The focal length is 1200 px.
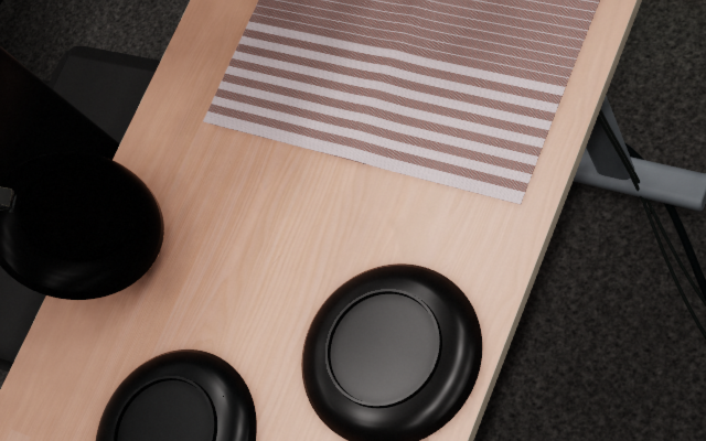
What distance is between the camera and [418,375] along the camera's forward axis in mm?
1273

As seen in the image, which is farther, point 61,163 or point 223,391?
point 61,163

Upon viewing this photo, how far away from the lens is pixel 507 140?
1.37 meters

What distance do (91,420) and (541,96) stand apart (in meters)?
0.66

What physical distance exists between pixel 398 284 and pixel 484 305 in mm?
98

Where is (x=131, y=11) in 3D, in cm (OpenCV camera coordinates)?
(-45.5, -43.0, 245.7)

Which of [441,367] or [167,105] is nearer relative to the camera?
[441,367]

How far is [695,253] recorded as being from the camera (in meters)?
1.83

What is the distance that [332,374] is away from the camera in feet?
4.29

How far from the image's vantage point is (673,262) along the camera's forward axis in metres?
1.83

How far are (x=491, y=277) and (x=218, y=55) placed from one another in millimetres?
506

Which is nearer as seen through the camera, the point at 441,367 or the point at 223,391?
the point at 441,367

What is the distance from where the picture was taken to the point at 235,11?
1.59 meters

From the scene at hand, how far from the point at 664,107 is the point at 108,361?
100.2cm

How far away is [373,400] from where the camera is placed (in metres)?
1.28

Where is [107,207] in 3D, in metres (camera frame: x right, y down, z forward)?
(-0.294, -0.015, 1.432)

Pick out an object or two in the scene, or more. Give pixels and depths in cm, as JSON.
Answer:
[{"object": "black plate", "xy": [424, 332], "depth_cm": 129.0}]

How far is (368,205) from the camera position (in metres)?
1.40
